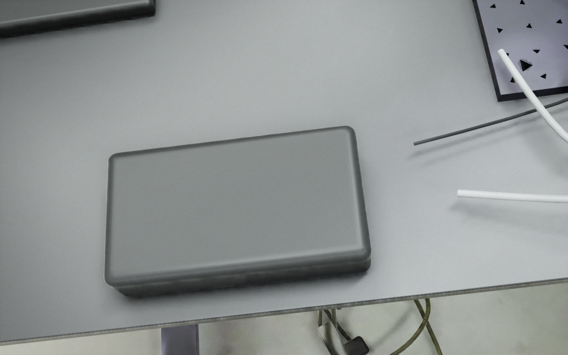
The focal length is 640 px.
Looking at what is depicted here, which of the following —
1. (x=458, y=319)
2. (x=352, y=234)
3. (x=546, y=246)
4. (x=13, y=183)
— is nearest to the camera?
(x=352, y=234)

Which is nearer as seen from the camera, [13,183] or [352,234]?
[352,234]

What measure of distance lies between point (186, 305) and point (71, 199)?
0.144 meters

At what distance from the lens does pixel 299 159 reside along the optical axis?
1.610ft

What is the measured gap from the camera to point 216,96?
1.899 ft

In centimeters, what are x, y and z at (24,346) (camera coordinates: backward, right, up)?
(-136.0, -55.0, -35.9)

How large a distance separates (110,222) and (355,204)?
0.611 ft

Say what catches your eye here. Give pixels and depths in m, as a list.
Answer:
- gray box (243, 204): 0.482 m

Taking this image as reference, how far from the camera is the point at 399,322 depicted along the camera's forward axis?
1.303 meters

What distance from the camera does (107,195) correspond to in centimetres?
50.2

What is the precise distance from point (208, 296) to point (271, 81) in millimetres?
200

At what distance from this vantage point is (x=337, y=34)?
58.9 cm

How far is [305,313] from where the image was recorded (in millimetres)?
1329

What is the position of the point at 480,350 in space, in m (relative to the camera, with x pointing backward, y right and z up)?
(-1.267, 0.388, -0.341)

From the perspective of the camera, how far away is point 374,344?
129.1 centimetres

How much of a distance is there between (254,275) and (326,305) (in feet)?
0.209

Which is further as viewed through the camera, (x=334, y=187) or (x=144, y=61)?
(x=144, y=61)

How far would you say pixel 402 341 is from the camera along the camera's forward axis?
128.8 cm
